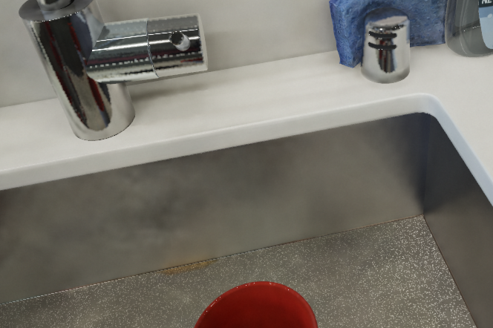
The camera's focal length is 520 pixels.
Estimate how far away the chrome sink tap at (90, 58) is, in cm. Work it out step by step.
Actual size ≈ 8.2 cm
Opposite edges: (48, 78), (146, 32)
Size in pixels = √((146 − 48)² + (78 − 32)²) = 108 px
Distance from the camera = focal length × actual size / size in pixels = 520 × 8.2 / 108 = 39.5 cm
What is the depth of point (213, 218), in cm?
48.6
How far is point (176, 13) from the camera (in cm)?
44.5
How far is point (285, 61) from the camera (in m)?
0.49
